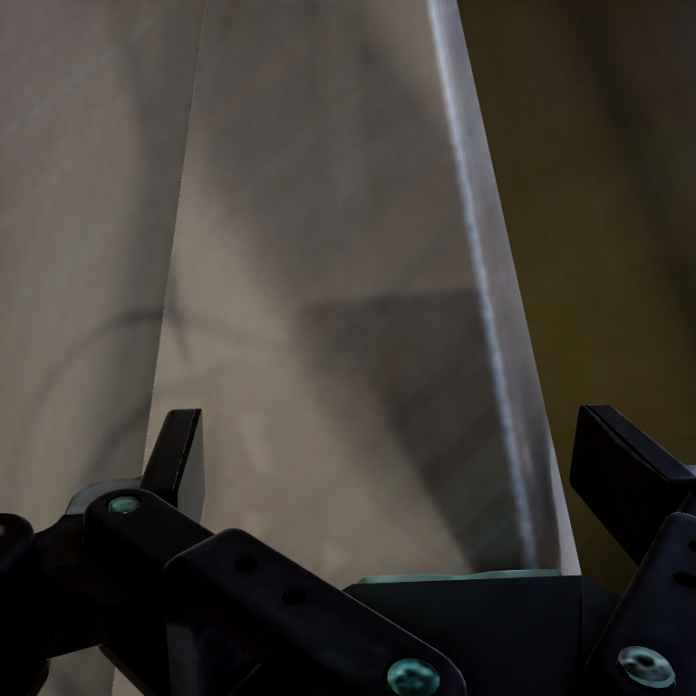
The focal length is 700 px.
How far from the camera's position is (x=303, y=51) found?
0.777 ft

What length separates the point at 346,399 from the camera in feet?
0.51

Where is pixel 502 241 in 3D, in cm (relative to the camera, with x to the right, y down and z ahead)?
(4.1, -2.8, 18.5)

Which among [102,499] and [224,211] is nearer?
[102,499]

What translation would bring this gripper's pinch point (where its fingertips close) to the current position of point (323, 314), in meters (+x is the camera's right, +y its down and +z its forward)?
(-0.015, -0.026, -0.001)

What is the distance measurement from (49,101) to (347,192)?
27.5 cm

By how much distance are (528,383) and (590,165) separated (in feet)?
1.83

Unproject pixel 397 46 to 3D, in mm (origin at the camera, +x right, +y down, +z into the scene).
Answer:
(15, -90, 208)

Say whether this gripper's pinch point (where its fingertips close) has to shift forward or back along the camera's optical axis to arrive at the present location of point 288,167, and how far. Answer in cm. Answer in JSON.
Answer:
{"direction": "forward", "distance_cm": 3.6}

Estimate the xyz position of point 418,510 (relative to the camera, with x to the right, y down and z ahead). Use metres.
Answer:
(0.013, 0.031, 0.133)

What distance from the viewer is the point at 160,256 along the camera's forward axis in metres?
0.25

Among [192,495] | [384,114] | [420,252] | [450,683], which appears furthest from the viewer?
[384,114]

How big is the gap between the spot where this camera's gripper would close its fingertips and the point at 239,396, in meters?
0.04

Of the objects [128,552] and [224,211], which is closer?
[128,552]

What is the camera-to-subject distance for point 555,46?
0.76m

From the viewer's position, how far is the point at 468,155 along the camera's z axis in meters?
0.18

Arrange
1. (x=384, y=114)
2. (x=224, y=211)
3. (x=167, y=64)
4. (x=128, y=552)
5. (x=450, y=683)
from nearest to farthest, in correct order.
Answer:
(x=450, y=683) < (x=128, y=552) < (x=384, y=114) < (x=224, y=211) < (x=167, y=64)

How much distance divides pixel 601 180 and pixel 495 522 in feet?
1.92

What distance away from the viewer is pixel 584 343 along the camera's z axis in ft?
1.85

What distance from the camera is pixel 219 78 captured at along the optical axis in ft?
0.85

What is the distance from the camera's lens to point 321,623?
0.08 meters

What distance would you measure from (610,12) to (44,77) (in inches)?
23.85

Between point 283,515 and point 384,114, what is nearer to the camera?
point 283,515

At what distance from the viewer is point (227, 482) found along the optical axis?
0.16 m

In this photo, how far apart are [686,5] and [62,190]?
67.4 cm

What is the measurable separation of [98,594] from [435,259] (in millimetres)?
98

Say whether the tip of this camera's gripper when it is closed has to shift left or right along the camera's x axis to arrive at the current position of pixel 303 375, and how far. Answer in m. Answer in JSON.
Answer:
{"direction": "left", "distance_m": 0.020}
